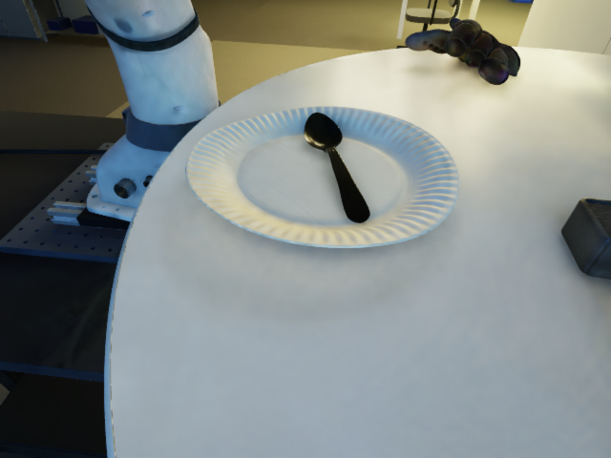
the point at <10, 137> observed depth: 0.788 m.
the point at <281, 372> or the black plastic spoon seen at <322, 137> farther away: The black plastic spoon seen at <322, 137>.
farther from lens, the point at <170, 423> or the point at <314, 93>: The point at <314, 93>.
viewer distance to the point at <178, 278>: 0.232 m.
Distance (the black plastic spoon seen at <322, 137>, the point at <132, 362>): 0.259 m.
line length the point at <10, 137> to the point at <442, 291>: 0.933 m.
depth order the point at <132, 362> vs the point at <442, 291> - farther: The point at <442, 291>.
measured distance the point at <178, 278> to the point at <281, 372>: 0.092 m.
